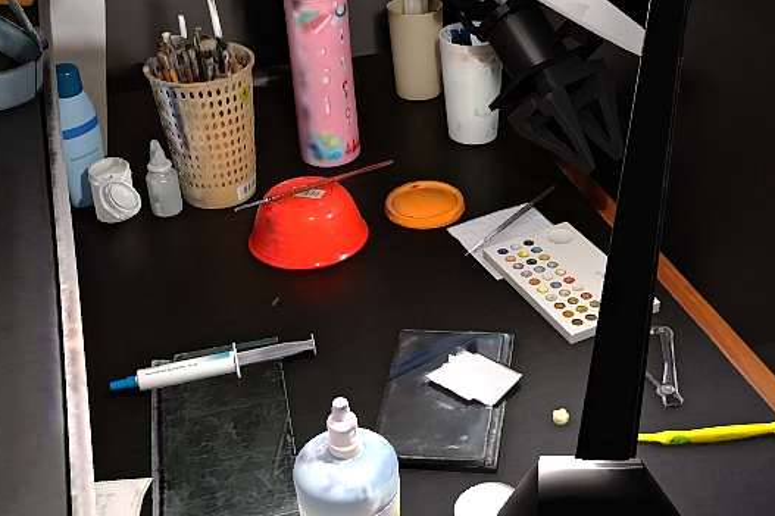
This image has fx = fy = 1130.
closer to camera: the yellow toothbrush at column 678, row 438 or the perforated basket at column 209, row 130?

yellow toothbrush

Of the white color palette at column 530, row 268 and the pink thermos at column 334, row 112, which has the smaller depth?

white color palette

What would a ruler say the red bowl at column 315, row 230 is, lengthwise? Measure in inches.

4.3

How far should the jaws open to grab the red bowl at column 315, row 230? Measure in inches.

2.9

